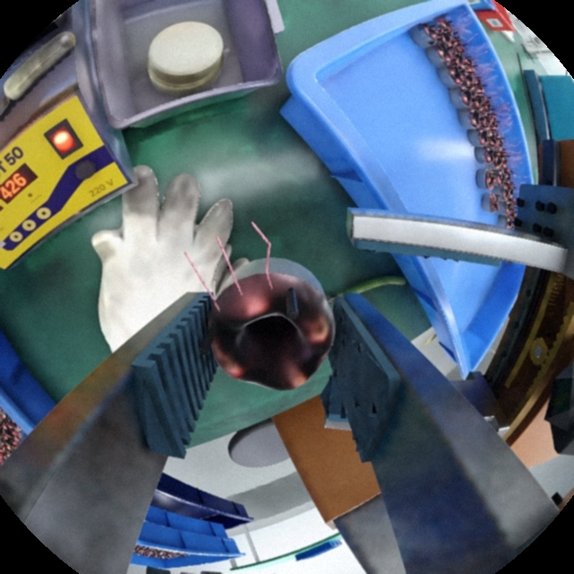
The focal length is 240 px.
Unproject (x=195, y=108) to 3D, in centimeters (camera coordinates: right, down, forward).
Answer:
(-7.2, -14.1, 14.8)

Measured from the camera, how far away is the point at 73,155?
3.31 inches

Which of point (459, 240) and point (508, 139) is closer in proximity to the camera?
point (459, 240)

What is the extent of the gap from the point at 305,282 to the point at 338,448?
32.5 centimetres

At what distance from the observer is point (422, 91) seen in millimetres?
204

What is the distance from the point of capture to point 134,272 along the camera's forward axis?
0.540 ft

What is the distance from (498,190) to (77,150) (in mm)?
563

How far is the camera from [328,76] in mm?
166

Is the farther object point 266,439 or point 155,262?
point 266,439

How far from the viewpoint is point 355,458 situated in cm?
26.3

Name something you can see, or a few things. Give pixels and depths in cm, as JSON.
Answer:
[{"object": "coil", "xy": [284, 337], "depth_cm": 7.6}]

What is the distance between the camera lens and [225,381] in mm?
249

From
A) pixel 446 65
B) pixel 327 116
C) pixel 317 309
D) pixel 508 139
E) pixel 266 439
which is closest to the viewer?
pixel 317 309

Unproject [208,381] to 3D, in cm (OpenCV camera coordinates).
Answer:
(-2.2, 2.6, 6.2)

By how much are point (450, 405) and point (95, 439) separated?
0.045 meters

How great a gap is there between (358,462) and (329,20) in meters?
0.528

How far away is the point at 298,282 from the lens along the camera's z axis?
6.0 centimetres

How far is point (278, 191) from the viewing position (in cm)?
19.9
